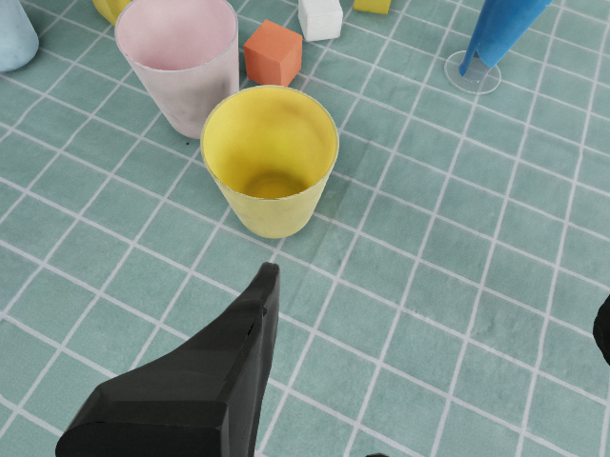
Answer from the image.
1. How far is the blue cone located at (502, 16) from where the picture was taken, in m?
0.273
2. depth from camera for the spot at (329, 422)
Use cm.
23.0
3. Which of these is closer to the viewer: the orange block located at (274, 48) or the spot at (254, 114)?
spot at (254, 114)
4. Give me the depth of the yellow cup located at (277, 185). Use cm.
28.8
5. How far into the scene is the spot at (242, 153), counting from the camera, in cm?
25.9
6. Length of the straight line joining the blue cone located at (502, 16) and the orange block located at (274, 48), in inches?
6.7
